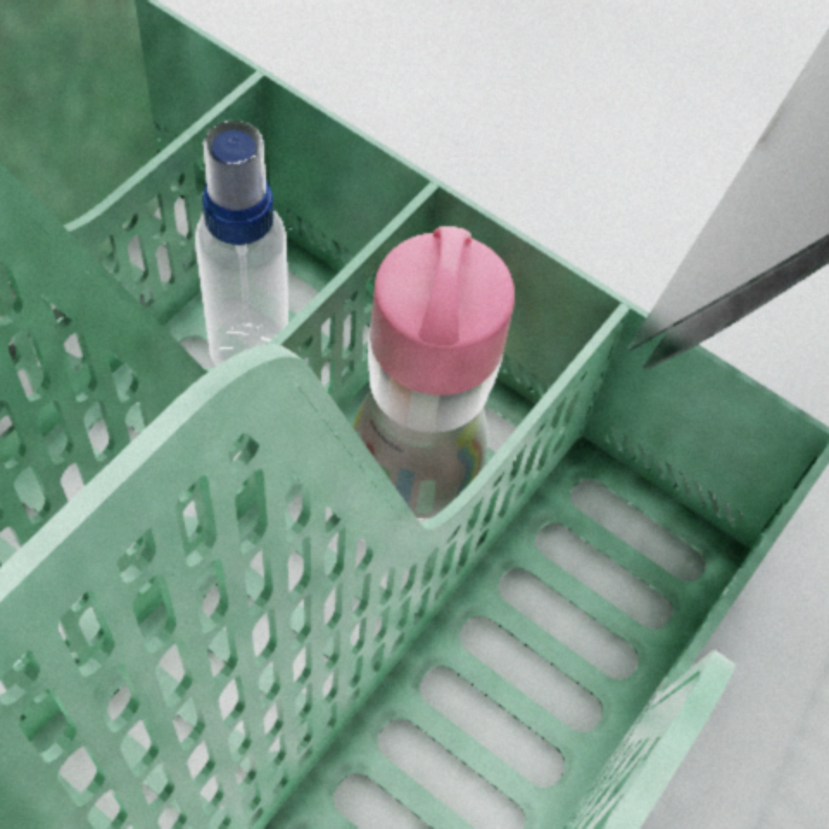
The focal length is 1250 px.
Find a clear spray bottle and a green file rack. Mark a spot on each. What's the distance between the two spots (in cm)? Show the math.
Clear spray bottle: pixel (232, 320), depth: about 45.6 cm
Green file rack: pixel (130, 491), depth: about 17.3 cm
Difference across the image: about 5.2 cm
Depth difference = 45.6 - 17.3 = 28.3 cm
Distance = sqrt(difference across the image^2 + depth difference^2) = sqrt(5.2^2 + 28.3^2) = 28.8 cm
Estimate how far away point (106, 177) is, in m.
0.487
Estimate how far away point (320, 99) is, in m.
0.577
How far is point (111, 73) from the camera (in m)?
0.450
